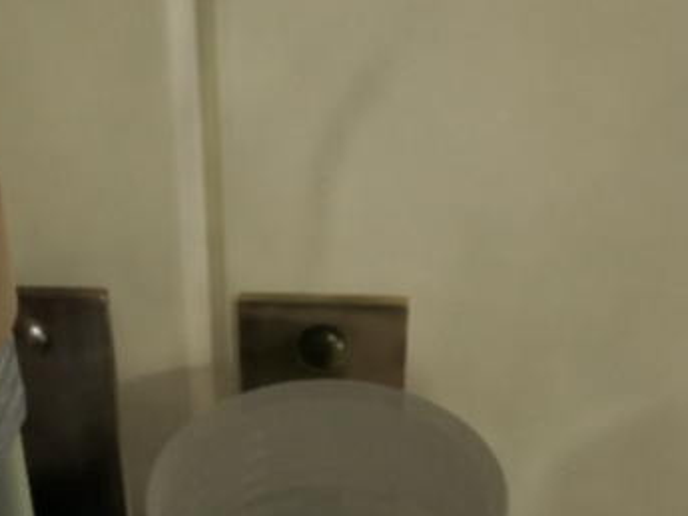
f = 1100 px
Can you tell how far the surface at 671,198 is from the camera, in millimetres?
Its depth is about 159 mm.
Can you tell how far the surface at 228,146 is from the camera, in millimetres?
Its depth is about 156 mm.
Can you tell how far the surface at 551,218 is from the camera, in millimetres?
Its depth is about 160 mm.
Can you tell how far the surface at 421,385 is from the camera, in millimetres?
Its depth is about 175 mm.
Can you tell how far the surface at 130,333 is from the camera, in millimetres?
Its depth is about 172 mm.
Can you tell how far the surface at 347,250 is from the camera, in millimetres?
Its depth is about 164 mm.
